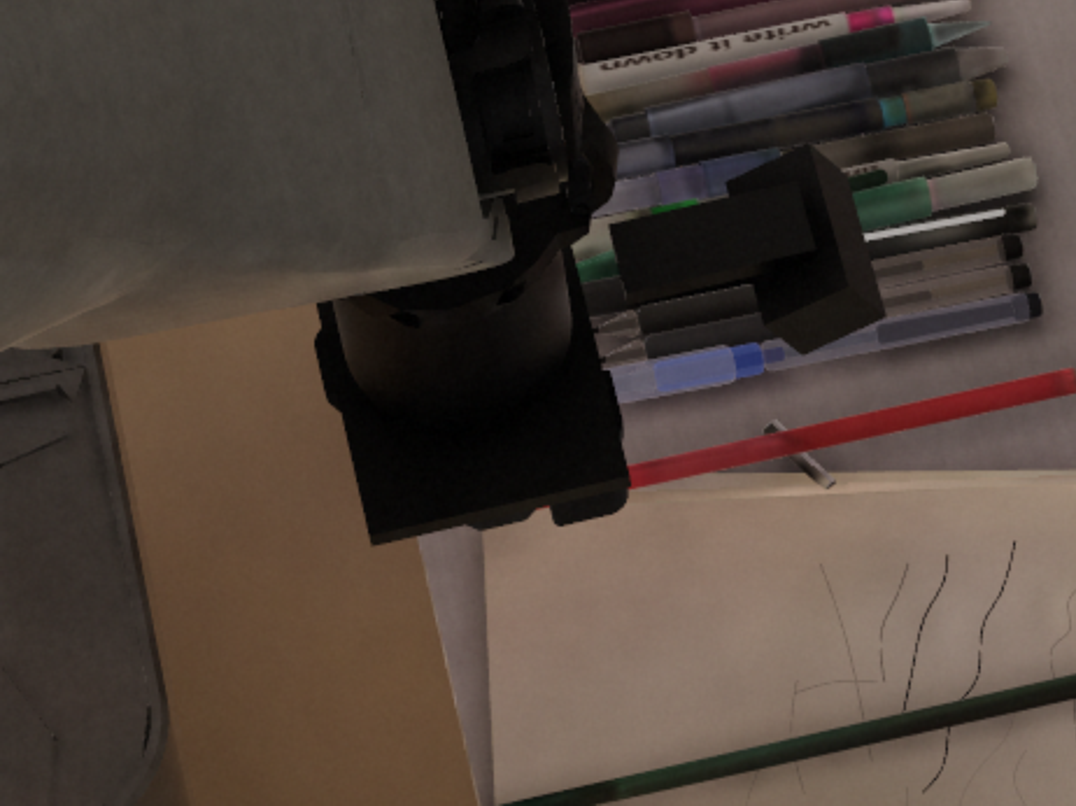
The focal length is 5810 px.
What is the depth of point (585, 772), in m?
1.520
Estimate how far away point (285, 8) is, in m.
1.200
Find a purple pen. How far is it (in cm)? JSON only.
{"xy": [674, 1], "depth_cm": 163.3}
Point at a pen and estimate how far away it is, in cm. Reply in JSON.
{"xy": [697, 140], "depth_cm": 160.7}
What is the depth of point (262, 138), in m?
1.184
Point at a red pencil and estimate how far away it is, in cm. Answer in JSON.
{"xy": [1018, 392], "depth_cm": 153.7}
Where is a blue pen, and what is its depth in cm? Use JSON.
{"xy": [953, 320], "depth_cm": 158.0}
